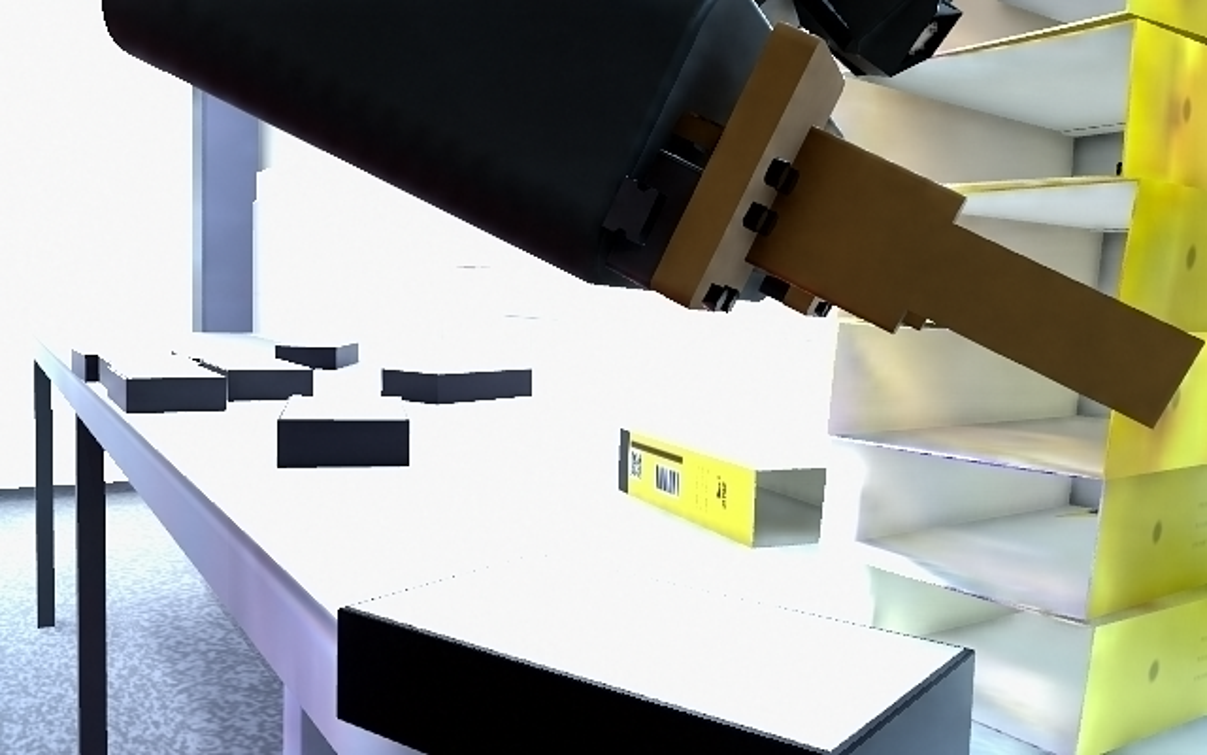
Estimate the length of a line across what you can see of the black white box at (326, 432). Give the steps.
Real span: about 9.9 cm
Edges: (277, 432), (410, 432)
Span in pixels = 410 - 277 = 133 px
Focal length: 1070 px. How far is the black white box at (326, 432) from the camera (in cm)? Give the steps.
Distance = focal length * real span / span in pixels = 1070 * 9.9 / 133 = 79.6 cm
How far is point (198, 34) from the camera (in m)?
0.155
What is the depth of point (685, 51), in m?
0.134
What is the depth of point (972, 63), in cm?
35.7
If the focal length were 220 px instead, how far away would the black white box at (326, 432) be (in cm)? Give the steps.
Distance = focal length * real span / span in pixels = 220 * 9.9 / 133 = 16.4 cm
